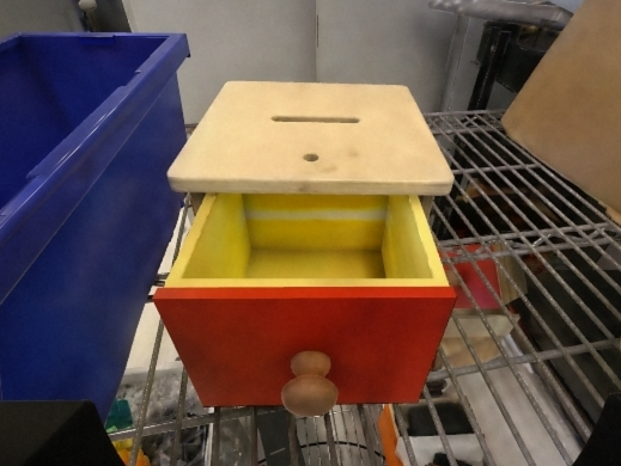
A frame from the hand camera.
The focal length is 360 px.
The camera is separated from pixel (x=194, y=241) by 164 millimetres.
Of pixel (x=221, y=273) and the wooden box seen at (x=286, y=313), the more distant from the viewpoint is pixel (x=221, y=273).
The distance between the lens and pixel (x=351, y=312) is 142 millimetres.
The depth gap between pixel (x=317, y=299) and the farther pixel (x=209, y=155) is 63 millimetres.
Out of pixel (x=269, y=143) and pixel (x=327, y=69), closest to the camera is pixel (x=269, y=143).
